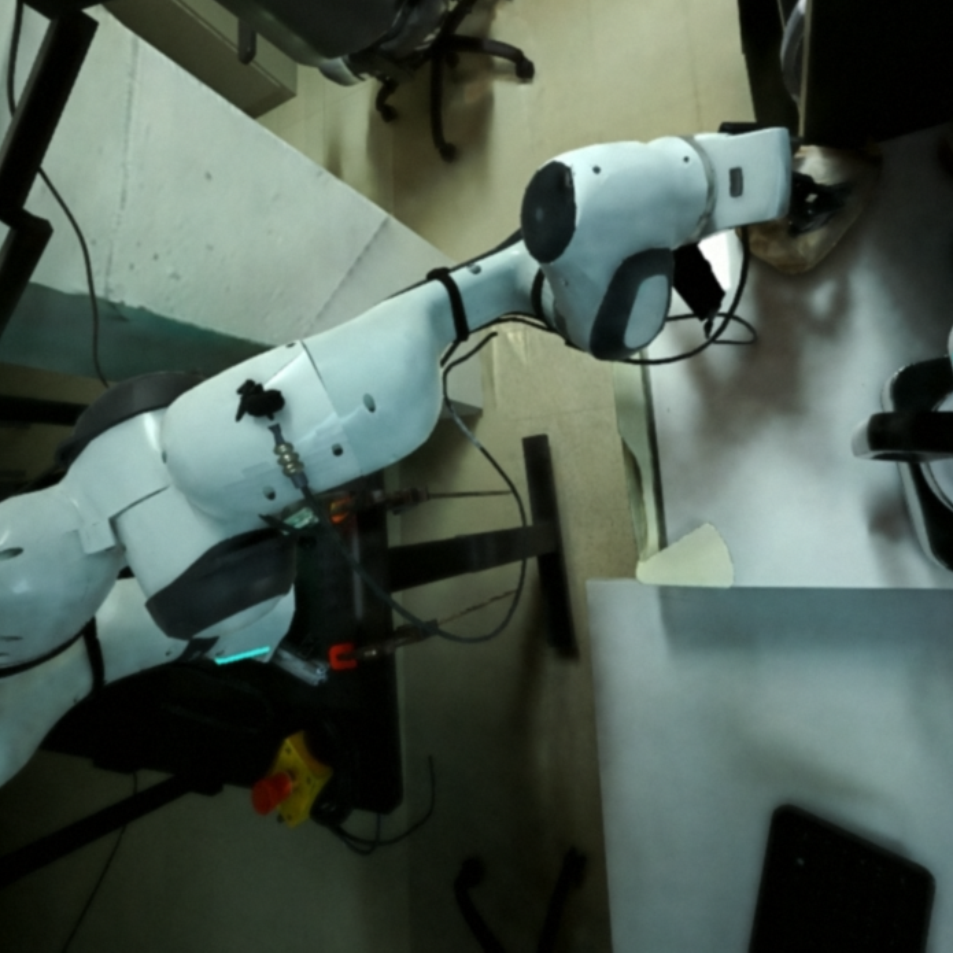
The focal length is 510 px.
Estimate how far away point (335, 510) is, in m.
0.76
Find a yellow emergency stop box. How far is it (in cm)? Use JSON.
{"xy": [294, 775], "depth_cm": 68.7}
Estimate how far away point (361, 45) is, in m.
1.38
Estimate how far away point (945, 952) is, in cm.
56.9
